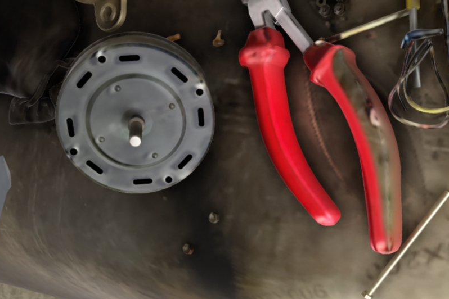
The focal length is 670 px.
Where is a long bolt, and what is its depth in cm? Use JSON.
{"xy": [368, 294], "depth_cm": 36.2}
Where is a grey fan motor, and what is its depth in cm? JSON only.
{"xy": [139, 129], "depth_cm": 37.0}
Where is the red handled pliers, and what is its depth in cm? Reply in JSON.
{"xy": [355, 94], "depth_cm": 35.3}
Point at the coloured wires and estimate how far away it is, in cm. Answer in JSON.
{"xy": [419, 32], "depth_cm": 33.5}
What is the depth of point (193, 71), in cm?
38.8
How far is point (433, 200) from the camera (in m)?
0.351
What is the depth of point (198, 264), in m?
0.435
